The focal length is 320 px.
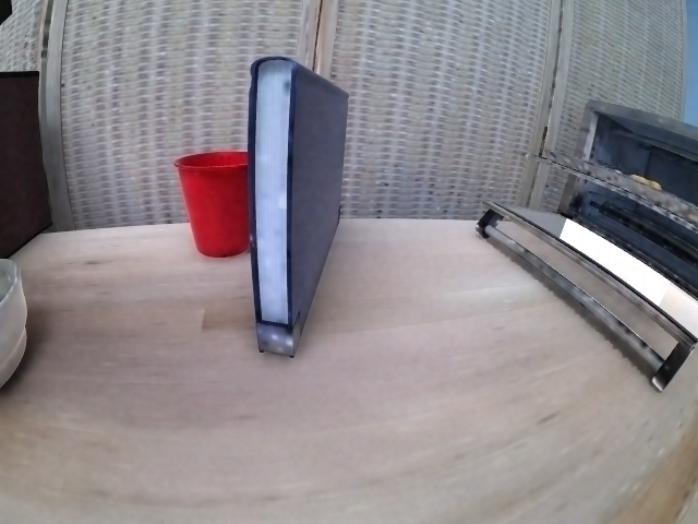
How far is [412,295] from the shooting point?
0.233m

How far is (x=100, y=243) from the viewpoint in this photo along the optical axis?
0.257 meters

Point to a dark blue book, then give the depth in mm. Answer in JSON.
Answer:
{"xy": [304, 103], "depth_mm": 122}

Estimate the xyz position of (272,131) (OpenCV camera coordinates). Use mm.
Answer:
(-30, -51, 116)

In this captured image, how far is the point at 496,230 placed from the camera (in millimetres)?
331

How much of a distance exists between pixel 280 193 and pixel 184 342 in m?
0.106

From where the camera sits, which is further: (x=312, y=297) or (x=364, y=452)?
(x=312, y=297)

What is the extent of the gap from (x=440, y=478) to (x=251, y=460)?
0.254 ft

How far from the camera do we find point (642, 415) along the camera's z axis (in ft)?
0.401

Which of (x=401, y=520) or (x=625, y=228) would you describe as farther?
(x=625, y=228)

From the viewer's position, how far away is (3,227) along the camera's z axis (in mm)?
194

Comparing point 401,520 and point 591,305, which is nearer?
point 401,520

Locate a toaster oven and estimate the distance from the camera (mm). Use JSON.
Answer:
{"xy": [632, 219], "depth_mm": 332}

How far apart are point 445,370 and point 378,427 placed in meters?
0.055

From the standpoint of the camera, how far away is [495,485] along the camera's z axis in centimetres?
10.2

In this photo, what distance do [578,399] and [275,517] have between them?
0.562 feet

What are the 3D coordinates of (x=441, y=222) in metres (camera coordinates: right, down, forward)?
(0.118, -0.051, 0.394)

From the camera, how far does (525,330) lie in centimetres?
20.2

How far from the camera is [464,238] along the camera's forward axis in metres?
0.351
